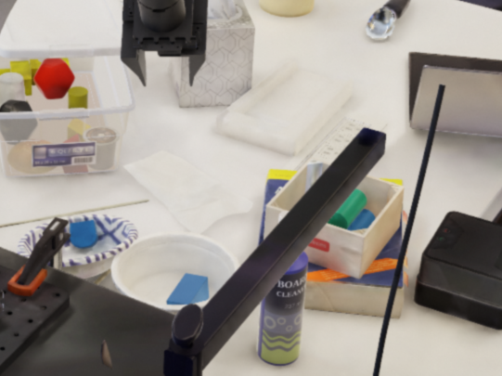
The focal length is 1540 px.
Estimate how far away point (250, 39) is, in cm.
226.3
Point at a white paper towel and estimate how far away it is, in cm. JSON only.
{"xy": [158, 176], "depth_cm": 210.7}
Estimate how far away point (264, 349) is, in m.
1.775
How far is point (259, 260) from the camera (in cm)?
103.3
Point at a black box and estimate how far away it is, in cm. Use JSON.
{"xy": [468, 247], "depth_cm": 189.2}
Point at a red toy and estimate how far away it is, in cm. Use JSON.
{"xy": [51, 72], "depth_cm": 226.0}
